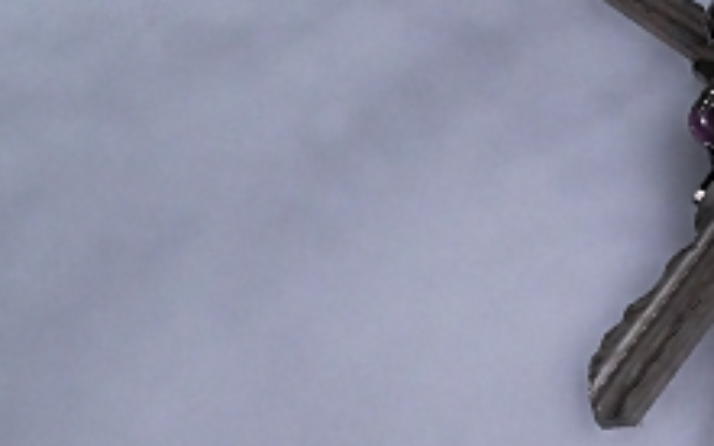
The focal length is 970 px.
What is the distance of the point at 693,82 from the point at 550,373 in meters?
0.046

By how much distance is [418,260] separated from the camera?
0.418 feet

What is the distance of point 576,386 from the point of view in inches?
4.25

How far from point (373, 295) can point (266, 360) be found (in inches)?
0.63

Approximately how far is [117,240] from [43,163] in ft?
0.111

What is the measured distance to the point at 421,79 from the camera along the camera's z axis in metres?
0.151

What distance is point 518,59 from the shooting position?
5.73 inches

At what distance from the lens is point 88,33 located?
7.98 inches

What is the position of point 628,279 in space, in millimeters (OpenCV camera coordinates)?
(30, 6, 114)

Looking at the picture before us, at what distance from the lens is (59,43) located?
205mm

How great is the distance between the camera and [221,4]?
0.189m

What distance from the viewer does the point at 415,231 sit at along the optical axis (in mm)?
131

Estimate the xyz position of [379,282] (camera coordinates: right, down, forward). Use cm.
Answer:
(0.3, 0.8, 12.7)

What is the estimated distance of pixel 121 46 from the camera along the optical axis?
0.194m

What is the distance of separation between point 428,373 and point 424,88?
0.051m

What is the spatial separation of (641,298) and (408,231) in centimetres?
3.4

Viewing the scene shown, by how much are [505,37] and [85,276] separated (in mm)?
75

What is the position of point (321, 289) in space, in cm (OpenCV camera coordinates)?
(-0.5, 0.9, 13.0)
